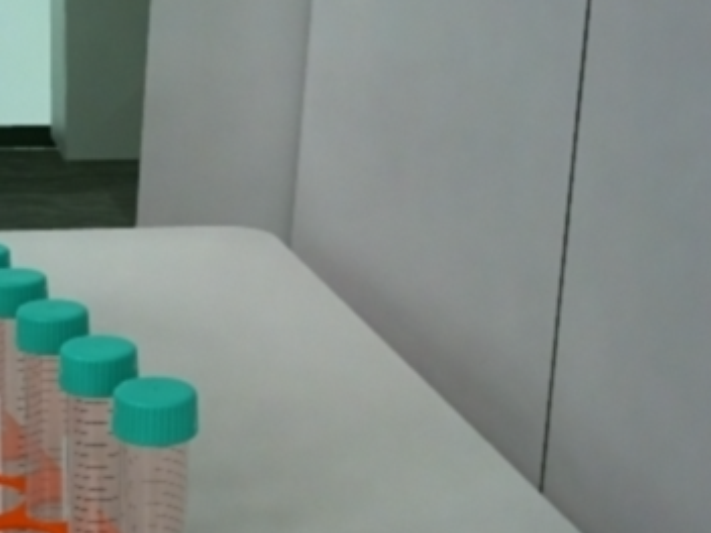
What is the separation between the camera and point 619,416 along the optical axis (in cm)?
60.4

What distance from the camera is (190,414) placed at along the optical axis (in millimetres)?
359

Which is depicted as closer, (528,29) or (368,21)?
(528,29)

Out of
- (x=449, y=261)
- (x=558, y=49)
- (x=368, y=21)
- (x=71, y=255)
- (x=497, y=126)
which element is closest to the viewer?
(x=558, y=49)

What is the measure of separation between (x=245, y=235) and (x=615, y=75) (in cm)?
45.1

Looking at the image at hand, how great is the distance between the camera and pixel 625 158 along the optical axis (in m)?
0.60

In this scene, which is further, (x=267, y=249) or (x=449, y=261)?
(x=267, y=249)

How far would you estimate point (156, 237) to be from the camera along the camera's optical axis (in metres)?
1.00

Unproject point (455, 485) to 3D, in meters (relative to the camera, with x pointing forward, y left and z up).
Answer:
(0.618, -0.041, -0.090)

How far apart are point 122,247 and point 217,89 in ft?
0.80

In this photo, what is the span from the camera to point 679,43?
554 millimetres

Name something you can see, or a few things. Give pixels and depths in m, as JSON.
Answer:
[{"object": "green capped test tube", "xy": [144, 471], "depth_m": 0.359}]

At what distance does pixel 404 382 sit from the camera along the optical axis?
2.423ft

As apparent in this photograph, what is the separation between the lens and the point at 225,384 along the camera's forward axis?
724 millimetres

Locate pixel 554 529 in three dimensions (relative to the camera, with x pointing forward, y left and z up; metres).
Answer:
(0.582, -0.076, -0.101)

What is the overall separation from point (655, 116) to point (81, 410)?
0.908ft

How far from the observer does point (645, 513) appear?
22.89 inches

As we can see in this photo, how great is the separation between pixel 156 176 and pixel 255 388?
61.9 centimetres
